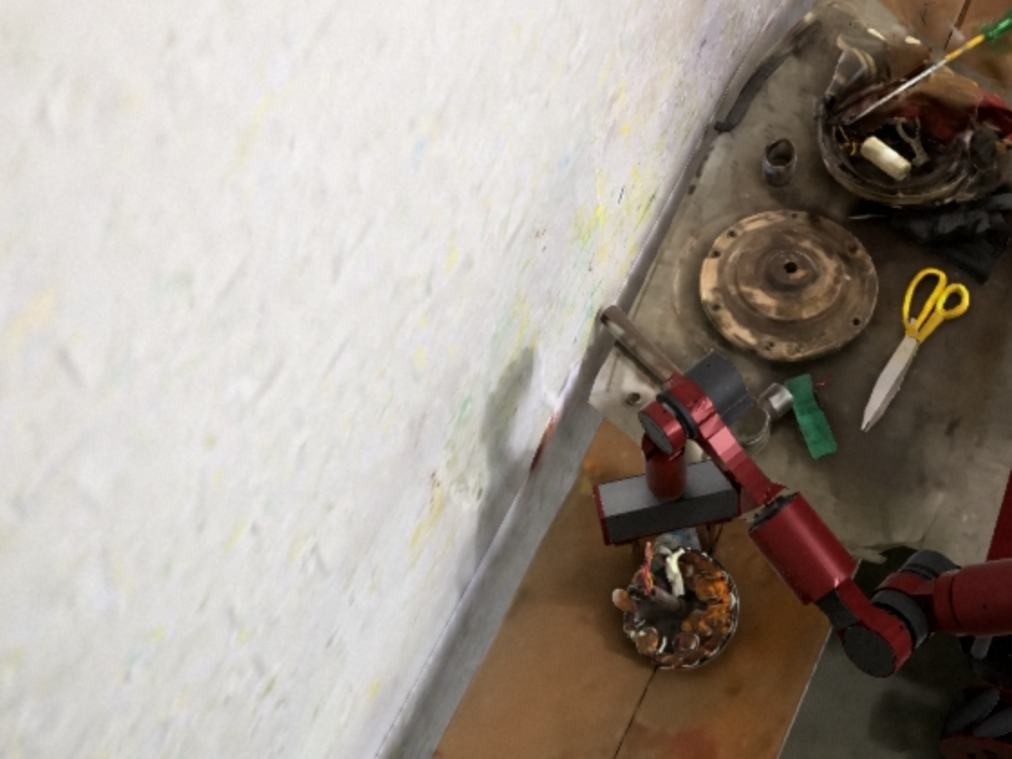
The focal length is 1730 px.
Not the length, the width: how wide is the copper wound stator? (Unit: metres) Answer: 0.13 m
Estimate how far from the lens the black cloth at pixel (x=946, y=239) is. (Unit: metres) Answer: 2.21 m
Let's figure out how wide the brown circular metal cover is. (Unit: metres) Answer: 0.22 m
camera to the brown circular metal cover distance pls
(Unit: metres) Answer: 2.14 m
